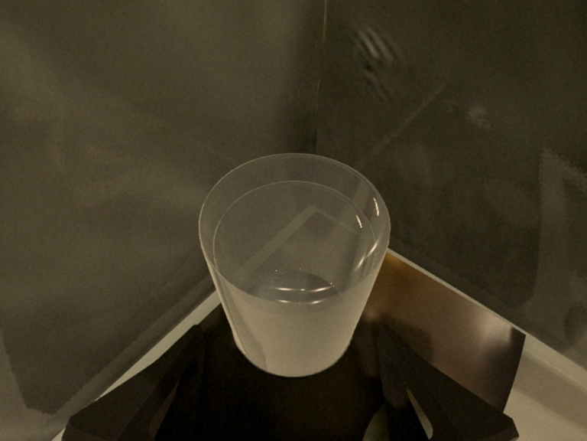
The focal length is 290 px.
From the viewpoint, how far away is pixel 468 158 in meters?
0.13

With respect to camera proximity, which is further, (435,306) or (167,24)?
(435,306)

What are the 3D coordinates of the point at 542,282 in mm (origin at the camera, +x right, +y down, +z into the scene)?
(159, 40, 132)

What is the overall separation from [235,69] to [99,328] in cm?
13.8

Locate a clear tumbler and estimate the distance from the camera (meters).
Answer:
[320,242], 0.079 meters

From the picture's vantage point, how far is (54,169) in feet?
0.23

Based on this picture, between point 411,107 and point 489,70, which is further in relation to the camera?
point 411,107

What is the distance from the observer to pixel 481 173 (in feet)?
0.43

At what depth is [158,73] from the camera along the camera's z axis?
8.4 centimetres

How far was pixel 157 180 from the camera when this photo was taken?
0.11 meters

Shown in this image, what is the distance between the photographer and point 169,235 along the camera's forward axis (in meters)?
0.13

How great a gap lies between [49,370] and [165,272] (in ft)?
0.28

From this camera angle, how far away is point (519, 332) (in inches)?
5.55

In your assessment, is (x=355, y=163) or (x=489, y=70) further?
(x=355, y=163)

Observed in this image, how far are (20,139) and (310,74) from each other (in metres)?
0.15

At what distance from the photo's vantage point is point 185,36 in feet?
0.28

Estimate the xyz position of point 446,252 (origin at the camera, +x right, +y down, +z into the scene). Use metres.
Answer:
(0.105, 0.022, 0.178)
